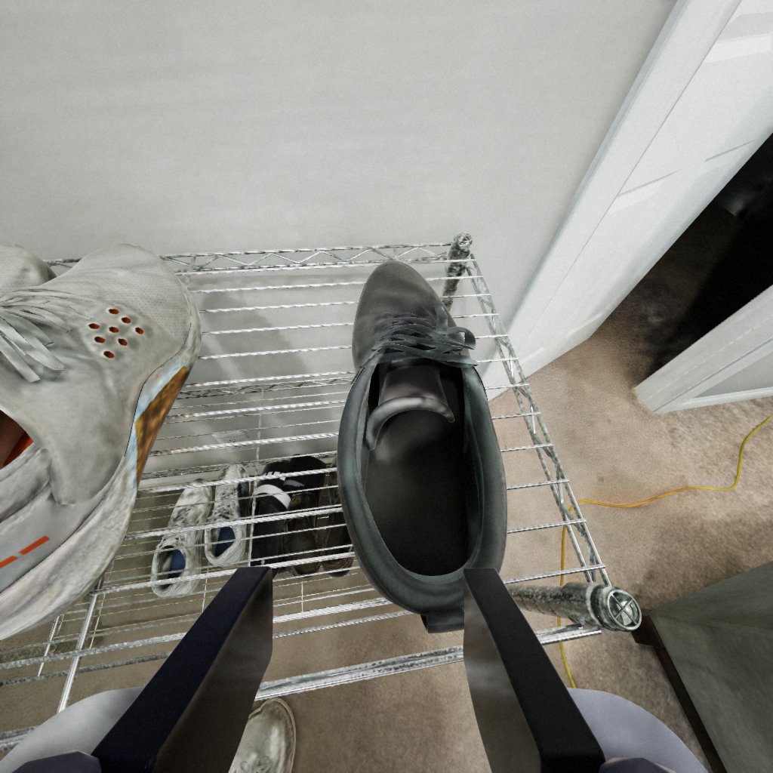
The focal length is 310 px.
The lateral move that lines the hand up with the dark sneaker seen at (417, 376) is 2.4 cm right.
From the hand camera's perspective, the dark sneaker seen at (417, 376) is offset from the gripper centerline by 5.7 cm up.
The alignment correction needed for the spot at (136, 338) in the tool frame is 17.7 cm left and 8.6 cm up.
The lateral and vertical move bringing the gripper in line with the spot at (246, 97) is 13.0 cm left and 32.7 cm up.
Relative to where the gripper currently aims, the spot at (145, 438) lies 16.9 cm left and 1.4 cm up.
